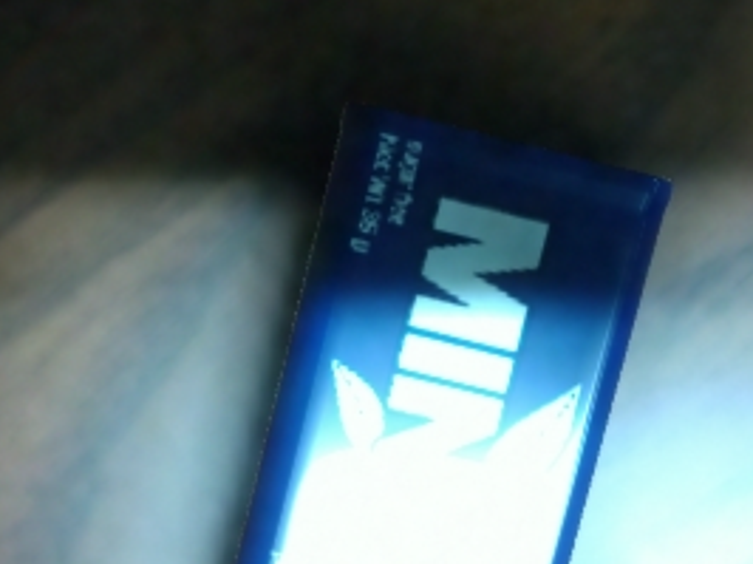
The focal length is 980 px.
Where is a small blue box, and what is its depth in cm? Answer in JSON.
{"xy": [519, 318], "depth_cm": 11.3}
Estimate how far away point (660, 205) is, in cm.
11.4
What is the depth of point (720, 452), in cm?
13.8
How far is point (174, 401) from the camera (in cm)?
13.7
